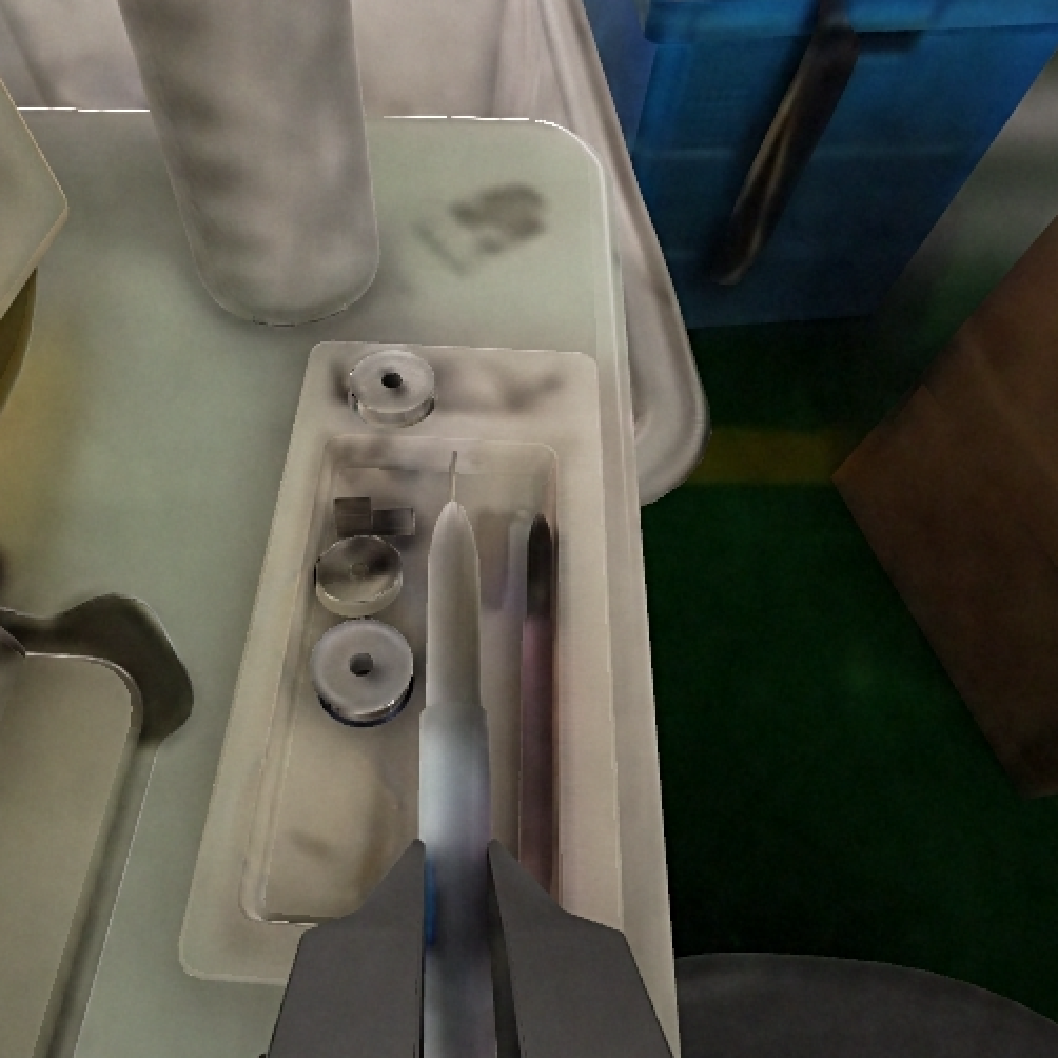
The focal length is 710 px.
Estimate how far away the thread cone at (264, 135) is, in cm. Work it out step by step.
True size ≈ 5.6 cm
Edges: (160, 147), (364, 124)
Size in pixels = √((364 - 160)² + (147 - 124)²) = 205 px
Depth = focal length × true size / size in pixels = 710 × 5.6 / 205 = 19.4 cm
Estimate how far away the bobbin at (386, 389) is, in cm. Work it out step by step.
True size ≈ 2.5 cm
Edges: (349, 389), (433, 389)
Size in pixels = 433 - 349 = 84 px
Depth = focal length × true size / size in pixels = 710 × 2.5 / 84 = 21.1 cm
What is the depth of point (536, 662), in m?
0.178
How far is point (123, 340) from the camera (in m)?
0.230
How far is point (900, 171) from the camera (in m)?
1.066
